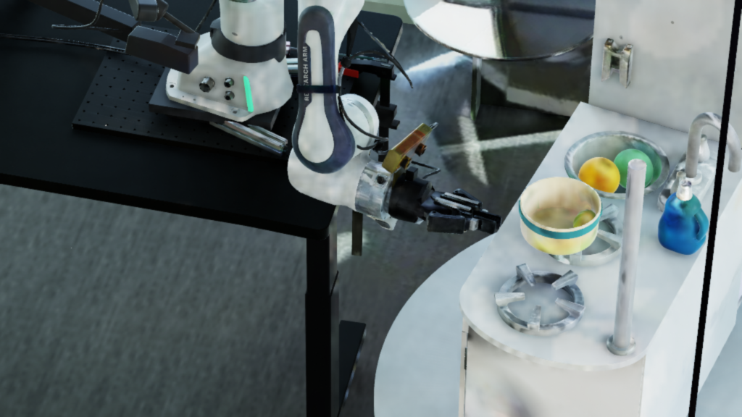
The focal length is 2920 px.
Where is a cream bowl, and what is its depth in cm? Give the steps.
Pixel: (544, 203)
Edges: (520, 215), (600, 215)
Apparent span = 600 - 520 = 80 px
Real span ≈ 12.2 cm
Depth = focal length * real span / apparent span = 2920 * 12.2 / 80 = 445.3 cm
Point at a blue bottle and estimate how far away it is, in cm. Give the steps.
Pixel: (693, 221)
Edges: (660, 217), (707, 229)
Apparent span = sqrt((707 - 660)^2 + (229 - 217)^2) = 49 px
Real span ≈ 7.5 cm
Depth = focal length * real span / apparent span = 2920 * 7.5 / 49 = 446.9 cm
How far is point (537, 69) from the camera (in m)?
6.52
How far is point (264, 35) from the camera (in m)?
5.04
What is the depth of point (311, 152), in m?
4.57
